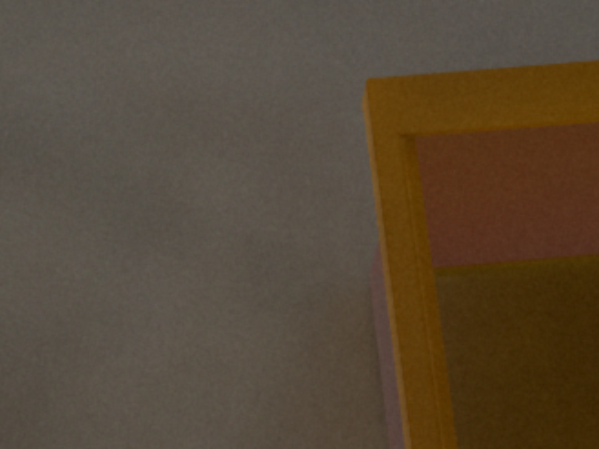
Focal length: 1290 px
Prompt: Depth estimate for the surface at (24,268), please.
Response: 41.5cm

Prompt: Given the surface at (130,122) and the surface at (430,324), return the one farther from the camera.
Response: The surface at (130,122)

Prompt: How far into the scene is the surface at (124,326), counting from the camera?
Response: 41.0cm

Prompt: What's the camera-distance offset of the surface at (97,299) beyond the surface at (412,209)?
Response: 11.8cm

